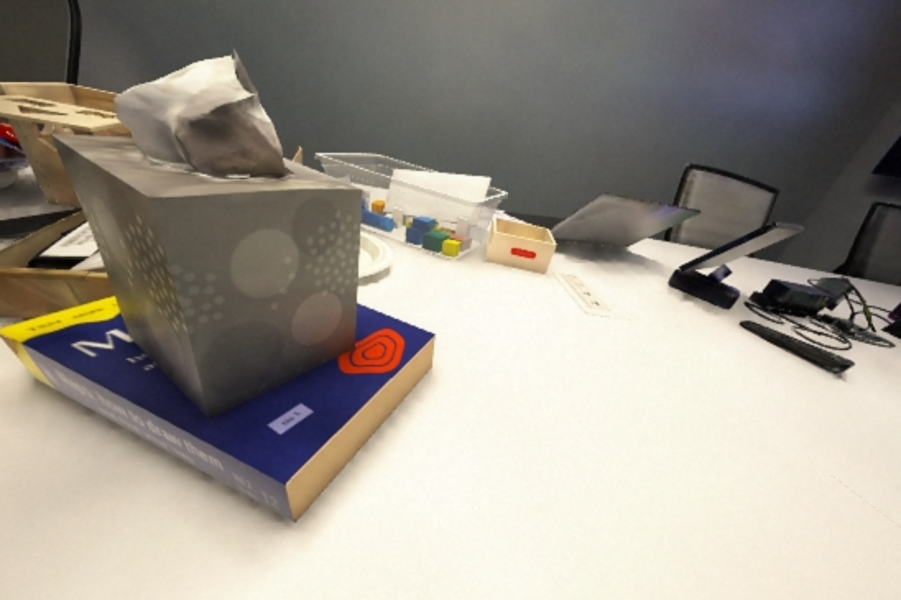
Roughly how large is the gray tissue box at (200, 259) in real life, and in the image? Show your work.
Physical span ~ 13.3 cm
Edges: (194, 404), (205, 174)
Apparent span = sqrt((205 - 194)**2 + (404 - 174)**2) = 230 px
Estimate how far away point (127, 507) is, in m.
0.194
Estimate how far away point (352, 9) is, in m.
1.547
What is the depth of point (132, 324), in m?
0.223
